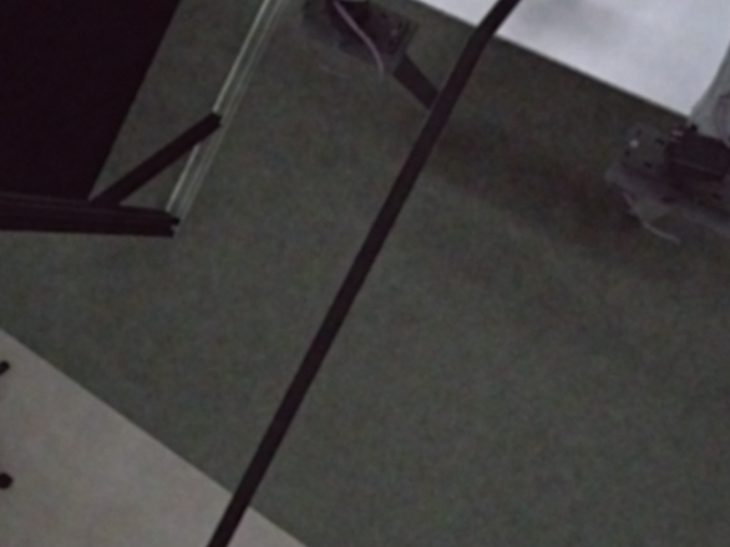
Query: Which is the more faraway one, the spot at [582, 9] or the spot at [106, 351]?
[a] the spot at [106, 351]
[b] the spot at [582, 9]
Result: a
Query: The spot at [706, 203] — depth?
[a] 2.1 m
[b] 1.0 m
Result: b
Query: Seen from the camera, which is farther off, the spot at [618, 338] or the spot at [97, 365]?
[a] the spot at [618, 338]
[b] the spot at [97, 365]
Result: b
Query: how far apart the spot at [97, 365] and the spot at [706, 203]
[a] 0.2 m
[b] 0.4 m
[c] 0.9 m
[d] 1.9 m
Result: d
